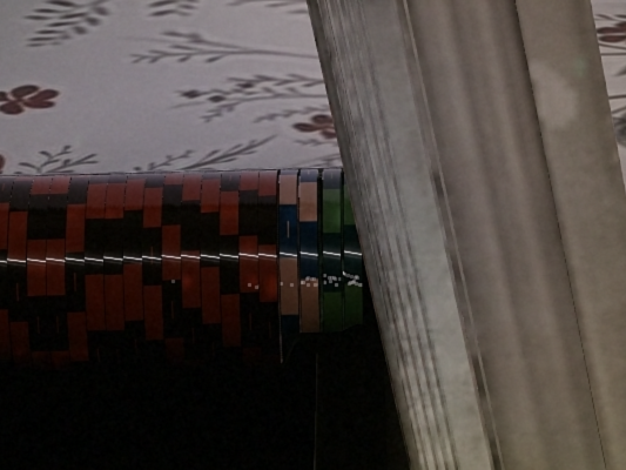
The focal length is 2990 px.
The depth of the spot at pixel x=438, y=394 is 35.4 centimeters.
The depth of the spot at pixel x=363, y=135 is 34.1 centimeters.
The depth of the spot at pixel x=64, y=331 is 52.3 centimeters.
